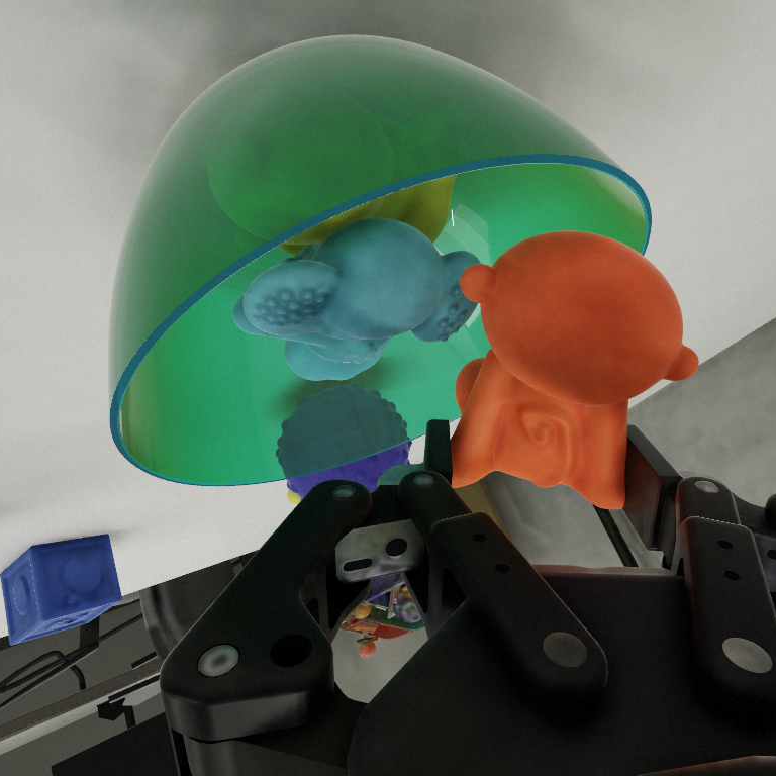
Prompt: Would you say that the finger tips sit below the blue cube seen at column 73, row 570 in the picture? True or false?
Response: False

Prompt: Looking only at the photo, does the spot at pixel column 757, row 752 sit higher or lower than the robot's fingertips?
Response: Lower

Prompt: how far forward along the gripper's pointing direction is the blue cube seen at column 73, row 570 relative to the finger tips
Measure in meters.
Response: 0.153 meters

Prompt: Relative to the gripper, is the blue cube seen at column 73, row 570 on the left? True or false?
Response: True

